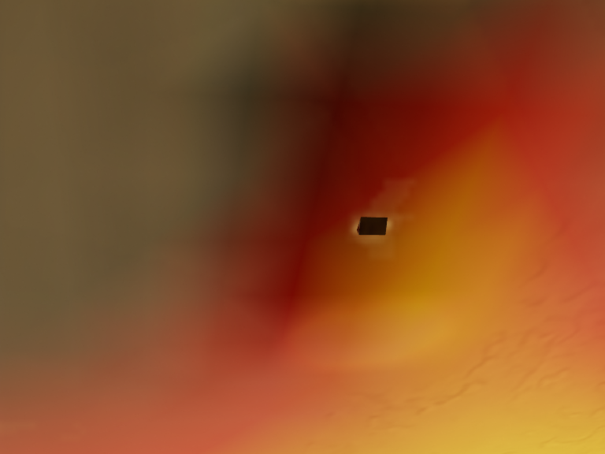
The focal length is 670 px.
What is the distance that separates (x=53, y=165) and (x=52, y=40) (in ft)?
0.09

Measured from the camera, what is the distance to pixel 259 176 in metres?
0.14

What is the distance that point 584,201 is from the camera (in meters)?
0.17

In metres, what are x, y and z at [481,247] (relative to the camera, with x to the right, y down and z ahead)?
(0.046, 0.005, 0.171)

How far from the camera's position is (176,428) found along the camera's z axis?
207mm

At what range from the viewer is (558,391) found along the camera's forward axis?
0.762ft

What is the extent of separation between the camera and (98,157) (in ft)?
0.43

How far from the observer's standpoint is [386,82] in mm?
131

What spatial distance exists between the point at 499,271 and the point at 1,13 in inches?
5.20

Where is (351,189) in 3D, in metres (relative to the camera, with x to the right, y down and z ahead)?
(0.011, -0.008, 0.150)

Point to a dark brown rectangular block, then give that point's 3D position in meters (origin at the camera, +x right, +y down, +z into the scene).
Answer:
(366, 224), at (0.015, -0.001, 0.157)

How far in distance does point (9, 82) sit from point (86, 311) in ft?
0.21

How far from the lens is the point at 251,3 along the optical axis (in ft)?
0.38

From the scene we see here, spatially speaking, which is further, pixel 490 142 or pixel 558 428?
pixel 558 428

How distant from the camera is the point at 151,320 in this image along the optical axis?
169 millimetres

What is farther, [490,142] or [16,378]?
[16,378]

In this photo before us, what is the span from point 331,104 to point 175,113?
3.1cm

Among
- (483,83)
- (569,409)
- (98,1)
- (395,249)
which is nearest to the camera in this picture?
(98,1)
